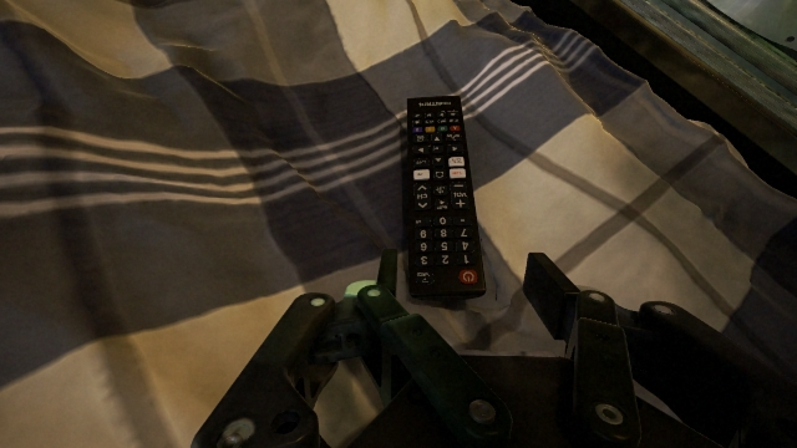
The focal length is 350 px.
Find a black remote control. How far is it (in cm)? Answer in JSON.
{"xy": [442, 136], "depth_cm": 25.0}
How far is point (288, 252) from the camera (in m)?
0.191
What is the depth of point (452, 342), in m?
0.187
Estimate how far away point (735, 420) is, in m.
0.098
